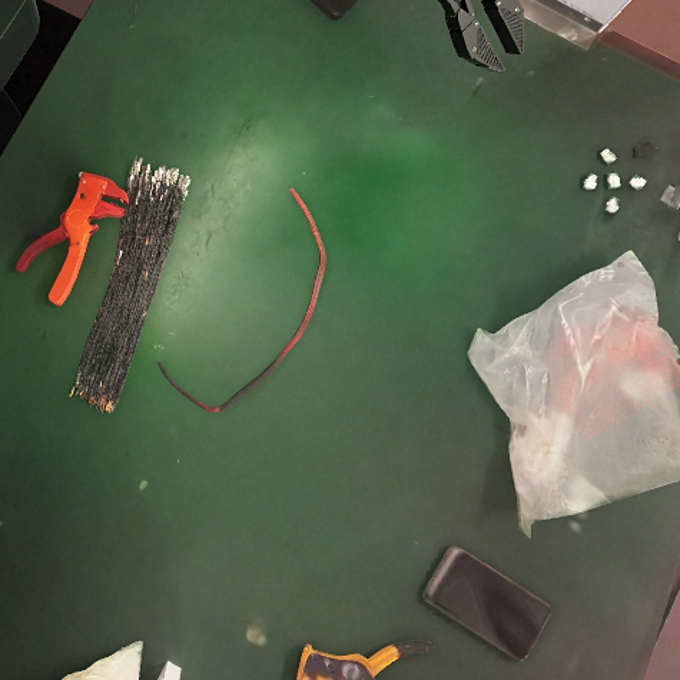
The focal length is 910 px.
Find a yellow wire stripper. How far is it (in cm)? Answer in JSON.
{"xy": [344, 669], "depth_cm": 106.8}
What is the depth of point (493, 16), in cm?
105.2
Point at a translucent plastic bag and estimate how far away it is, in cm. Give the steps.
Location: (601, 411)
Opposite edges: (547, 300), (622, 499)
Span in pixels = √((622 - 547)² + (499 - 300)²) = 213 px
True span ≈ 25.5 cm
Depth = focal length · true span / span in pixels = 910 · 25.5 / 213 = 108.9 cm
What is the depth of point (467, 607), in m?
1.09
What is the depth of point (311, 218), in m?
1.17
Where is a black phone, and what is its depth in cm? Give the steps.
Location: (490, 597)
Opposite edges: (435, 570), (537, 635)
Span in pixels = √((537 - 435)² + (635 - 570)²) = 121 px
True span ≈ 14.2 cm
Depth = focal length · true span / span in pixels = 910 · 14.2 / 121 = 106.8 cm
